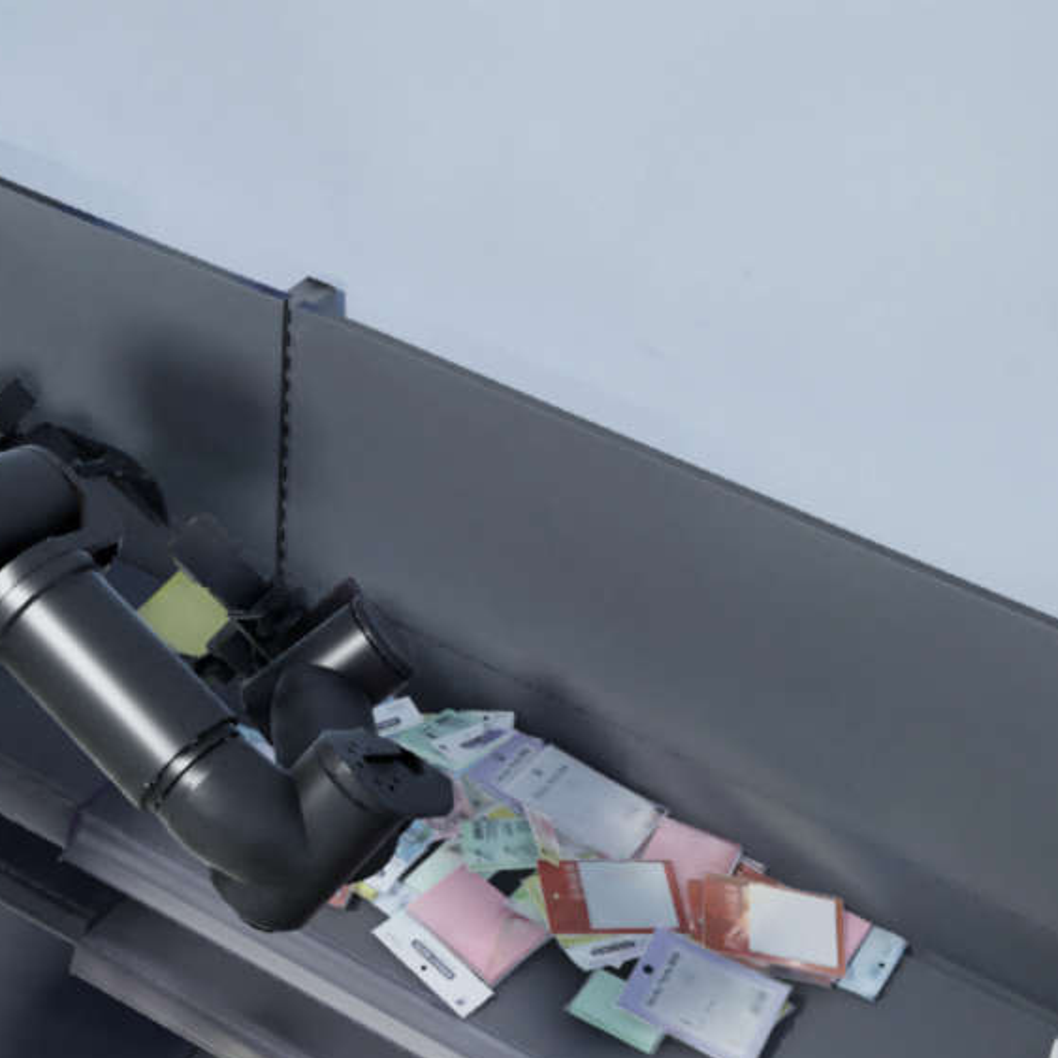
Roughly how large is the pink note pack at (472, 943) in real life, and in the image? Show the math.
Actual span: about 10.7 cm
Endpoints: (420, 892), (505, 976)
Apparent span = sqrt((505 - 420)^2 + (976 - 892)^2) = 120 px
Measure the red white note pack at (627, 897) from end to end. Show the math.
Actual span: about 12.7 cm
Endpoints: (542, 897), (682, 897)
Apparent span = 682 - 542 = 140 px
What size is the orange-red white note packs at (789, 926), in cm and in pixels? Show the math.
Actual span: about 13.1 cm
Endpoints: (702, 909), (845, 938)
Apparent span = sqrt((845 - 702)^2 + (938 - 909)^2) = 146 px
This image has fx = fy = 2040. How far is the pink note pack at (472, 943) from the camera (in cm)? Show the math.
Depth = focal length * actual span / apparent span = 2040 * 10.7 / 120 = 181.9 cm
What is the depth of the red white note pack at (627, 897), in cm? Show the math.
Depth = focal length * actual span / apparent span = 2040 * 12.7 / 140 = 185.1 cm
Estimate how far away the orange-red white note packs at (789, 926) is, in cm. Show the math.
Depth = focal length * actual span / apparent span = 2040 * 13.1 / 146 = 183.0 cm
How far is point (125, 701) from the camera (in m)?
1.28
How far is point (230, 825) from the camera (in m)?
1.27
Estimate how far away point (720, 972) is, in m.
1.75
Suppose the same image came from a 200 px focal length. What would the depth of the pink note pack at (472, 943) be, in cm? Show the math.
Depth = focal length * actual span / apparent span = 200 * 10.7 / 120 = 17.8 cm
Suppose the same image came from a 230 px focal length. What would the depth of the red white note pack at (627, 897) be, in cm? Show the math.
Depth = focal length * actual span / apparent span = 230 * 12.7 / 140 = 20.9 cm
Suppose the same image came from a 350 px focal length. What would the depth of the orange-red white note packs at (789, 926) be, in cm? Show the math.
Depth = focal length * actual span / apparent span = 350 * 13.1 / 146 = 31.4 cm
